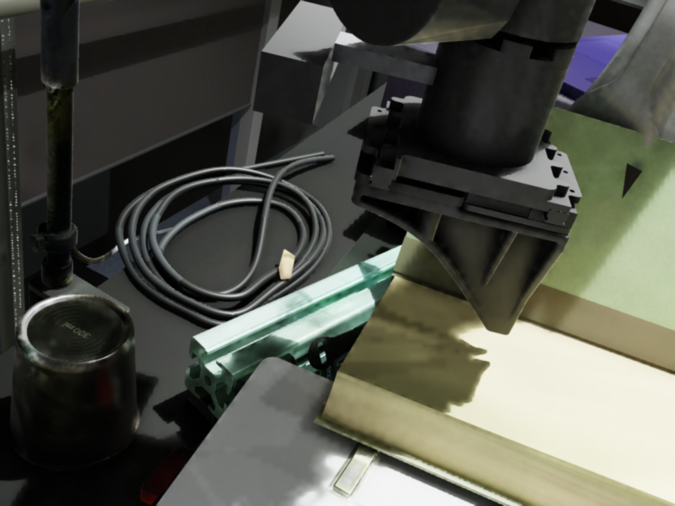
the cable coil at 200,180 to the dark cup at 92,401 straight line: 30.4 cm
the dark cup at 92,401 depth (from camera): 34.9 cm
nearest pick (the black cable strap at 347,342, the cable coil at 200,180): the black cable strap
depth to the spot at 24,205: 144.7 cm
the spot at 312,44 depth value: 29.1 cm
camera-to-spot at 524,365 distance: 38.9 cm
